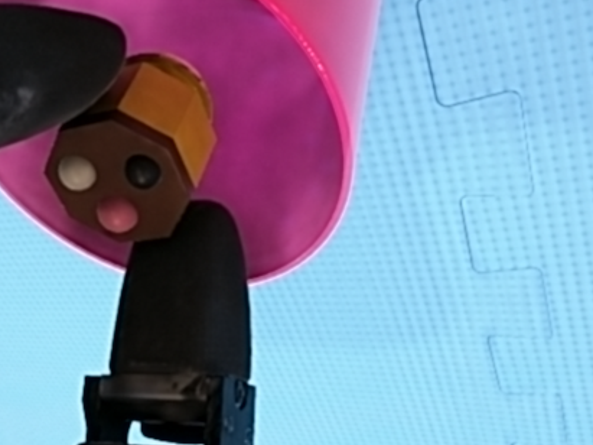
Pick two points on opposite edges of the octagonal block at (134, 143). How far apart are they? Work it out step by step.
Real size ≈ 3.2 cm
Edges: (92, 229), (178, 57)
Apparent size = √((178 − 92)² + (229 − 57)²) = 192 px
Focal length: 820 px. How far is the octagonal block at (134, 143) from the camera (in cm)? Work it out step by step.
Distance from the camera = focal length × real size ÷ apparent size = 820 × 3.2 ÷ 192 = 13.7 cm
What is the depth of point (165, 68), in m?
0.138
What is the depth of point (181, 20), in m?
0.192
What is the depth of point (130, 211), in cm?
13.2
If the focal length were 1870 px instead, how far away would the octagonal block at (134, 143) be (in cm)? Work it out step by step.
Distance from the camera = focal length × real size ÷ apparent size = 1870 × 3.2 ÷ 192 = 31.2 cm
